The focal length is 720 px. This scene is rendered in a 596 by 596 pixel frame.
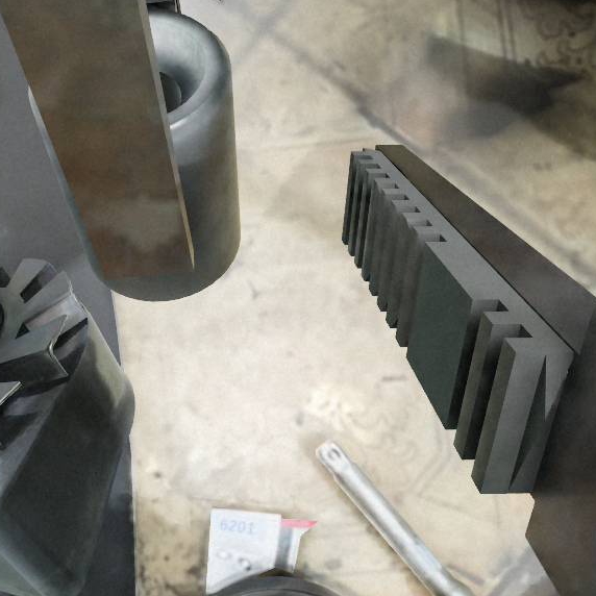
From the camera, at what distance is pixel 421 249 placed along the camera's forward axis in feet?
0.226

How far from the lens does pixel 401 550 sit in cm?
38.4

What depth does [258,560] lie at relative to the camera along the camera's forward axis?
38.1 cm

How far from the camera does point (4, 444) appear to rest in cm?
26.3

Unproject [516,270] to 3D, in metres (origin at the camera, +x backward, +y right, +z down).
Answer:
(-0.061, 0.017, -0.002)

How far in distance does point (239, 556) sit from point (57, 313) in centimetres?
17.2

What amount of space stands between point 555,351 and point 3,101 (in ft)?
1.389

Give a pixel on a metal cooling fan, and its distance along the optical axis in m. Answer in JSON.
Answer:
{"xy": [50, 307], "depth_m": 0.299}

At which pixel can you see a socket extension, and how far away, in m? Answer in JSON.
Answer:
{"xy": [396, 531], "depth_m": 0.384}

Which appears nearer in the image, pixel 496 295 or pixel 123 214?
pixel 496 295

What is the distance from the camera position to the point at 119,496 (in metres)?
0.384

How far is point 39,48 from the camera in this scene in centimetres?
6.7

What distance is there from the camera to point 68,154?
78mm

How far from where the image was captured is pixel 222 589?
36.9 cm

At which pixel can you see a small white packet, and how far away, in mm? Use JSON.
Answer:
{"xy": [275, 544], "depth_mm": 383}

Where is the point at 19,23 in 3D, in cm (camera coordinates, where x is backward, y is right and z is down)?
(-6.4, -2.5, -2.5)

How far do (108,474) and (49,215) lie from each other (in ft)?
0.568
